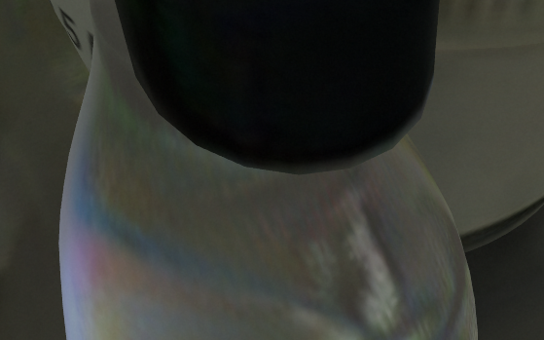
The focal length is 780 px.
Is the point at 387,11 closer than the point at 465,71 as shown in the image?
Yes

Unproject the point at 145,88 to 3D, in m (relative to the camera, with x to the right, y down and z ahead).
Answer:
(-0.012, -0.008, 0.074)

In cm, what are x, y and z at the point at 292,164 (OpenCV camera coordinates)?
(0.2, -0.1, 6.9)

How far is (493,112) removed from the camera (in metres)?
0.159

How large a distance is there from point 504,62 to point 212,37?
0.096 meters

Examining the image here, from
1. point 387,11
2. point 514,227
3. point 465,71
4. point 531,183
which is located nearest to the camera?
point 387,11

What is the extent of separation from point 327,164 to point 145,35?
1.9 cm

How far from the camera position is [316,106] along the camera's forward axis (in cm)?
6.5

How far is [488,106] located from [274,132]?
0.330 feet

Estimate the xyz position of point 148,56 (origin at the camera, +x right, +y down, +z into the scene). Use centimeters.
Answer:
(-1.1, -1.0, 6.8)

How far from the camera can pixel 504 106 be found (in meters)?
0.158

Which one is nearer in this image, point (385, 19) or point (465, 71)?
point (385, 19)

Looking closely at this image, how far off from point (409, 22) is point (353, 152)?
0.041 feet

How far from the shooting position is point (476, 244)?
23.1 cm

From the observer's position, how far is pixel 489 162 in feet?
0.591

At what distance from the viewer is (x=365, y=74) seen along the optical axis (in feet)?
0.210

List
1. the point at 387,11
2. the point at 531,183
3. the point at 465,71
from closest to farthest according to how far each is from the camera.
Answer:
the point at 387,11, the point at 465,71, the point at 531,183

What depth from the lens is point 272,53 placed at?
6.0 centimetres

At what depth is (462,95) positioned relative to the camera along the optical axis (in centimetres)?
15.2

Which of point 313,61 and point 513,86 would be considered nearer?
point 313,61

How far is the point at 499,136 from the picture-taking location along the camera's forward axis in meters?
0.170

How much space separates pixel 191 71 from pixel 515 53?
9.3 centimetres
